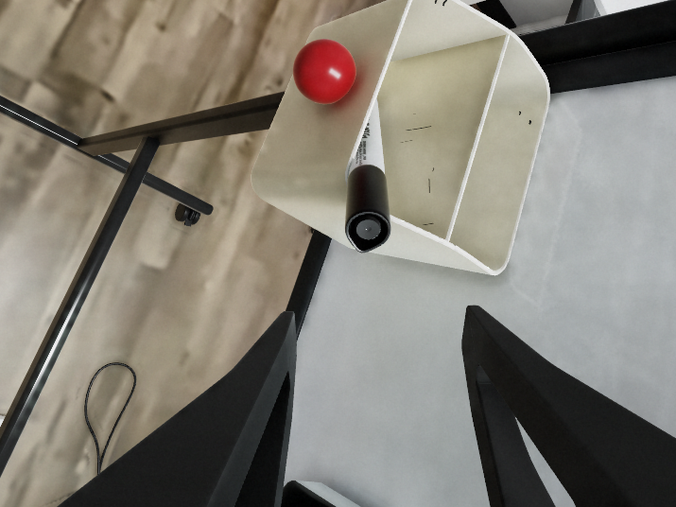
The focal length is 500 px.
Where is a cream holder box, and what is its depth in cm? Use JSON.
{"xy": [455, 97], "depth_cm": 26.2}
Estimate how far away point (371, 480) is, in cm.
25.8
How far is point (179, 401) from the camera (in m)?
1.166
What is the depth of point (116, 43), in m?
1.057
